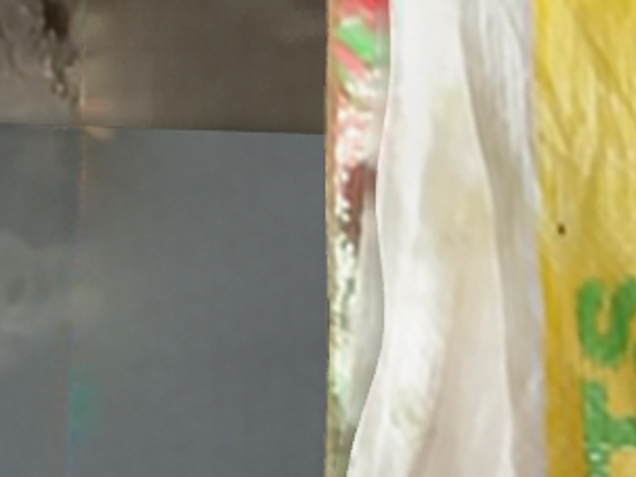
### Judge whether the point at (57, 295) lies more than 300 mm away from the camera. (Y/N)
Y.

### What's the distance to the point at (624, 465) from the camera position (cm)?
Roughly 41.5 cm from the viewpoint.

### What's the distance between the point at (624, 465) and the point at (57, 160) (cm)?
40.6 cm or so.

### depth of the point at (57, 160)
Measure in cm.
Somewhere near 75.0 cm.

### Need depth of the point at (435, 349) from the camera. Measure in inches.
Looks like 16.5 in.

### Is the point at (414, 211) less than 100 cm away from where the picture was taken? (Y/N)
Y.

